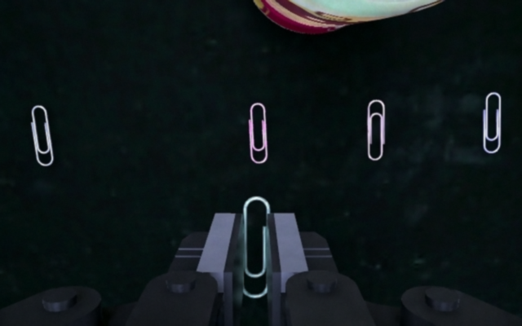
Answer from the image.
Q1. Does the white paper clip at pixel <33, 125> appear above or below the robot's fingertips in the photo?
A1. above

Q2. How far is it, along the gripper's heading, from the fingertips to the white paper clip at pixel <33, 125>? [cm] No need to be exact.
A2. 11 cm

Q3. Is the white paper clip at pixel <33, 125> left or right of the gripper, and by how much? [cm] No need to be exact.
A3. left by 10 cm

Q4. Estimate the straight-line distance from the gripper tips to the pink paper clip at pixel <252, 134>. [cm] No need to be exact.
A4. 11 cm

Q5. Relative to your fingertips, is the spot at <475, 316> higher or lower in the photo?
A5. lower

